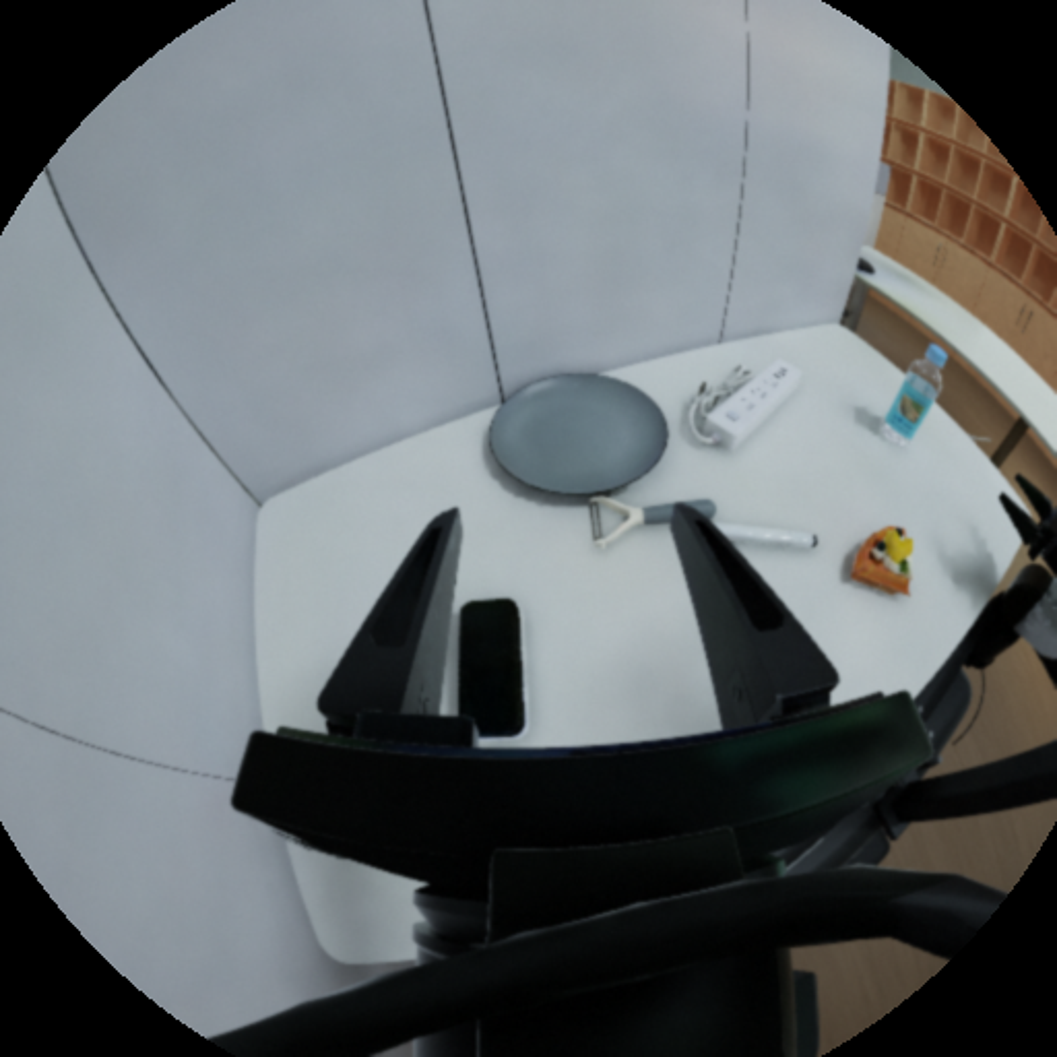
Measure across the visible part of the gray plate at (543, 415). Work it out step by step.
True size ~ 22.4 cm
Edges: (489, 434), (668, 434)
Apparent size = 668 - 489 = 179 px
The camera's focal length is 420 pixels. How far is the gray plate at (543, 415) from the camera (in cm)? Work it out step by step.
Distance = focal length * true size / apparent size = 420 * 22.4 / 179 = 52.6 cm
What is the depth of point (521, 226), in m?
0.39
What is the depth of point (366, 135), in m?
0.25
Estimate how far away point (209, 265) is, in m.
0.28
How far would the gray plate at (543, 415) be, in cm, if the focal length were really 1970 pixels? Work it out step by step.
Distance = focal length * true size / apparent size = 1970 * 22.4 / 179 = 246.5 cm
